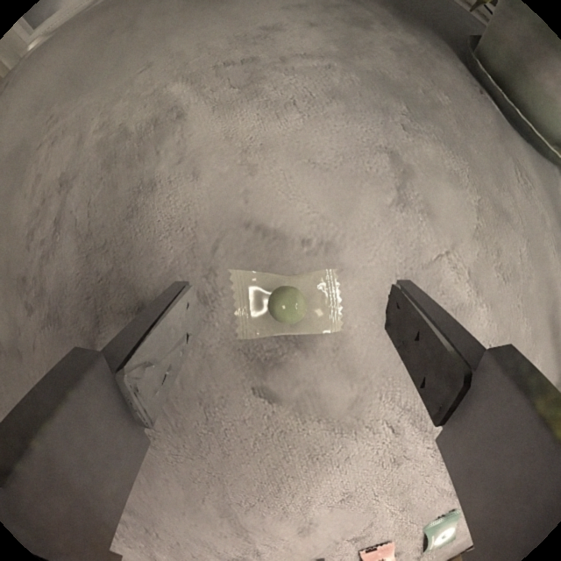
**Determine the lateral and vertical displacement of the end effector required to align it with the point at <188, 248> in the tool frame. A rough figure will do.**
left by 0.05 meters; up by 0.01 meters

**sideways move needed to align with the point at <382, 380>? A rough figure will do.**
right by 0.04 meters

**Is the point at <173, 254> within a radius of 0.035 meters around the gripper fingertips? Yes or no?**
no

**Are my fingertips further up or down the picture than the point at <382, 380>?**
up

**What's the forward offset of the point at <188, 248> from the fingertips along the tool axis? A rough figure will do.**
0.04 meters

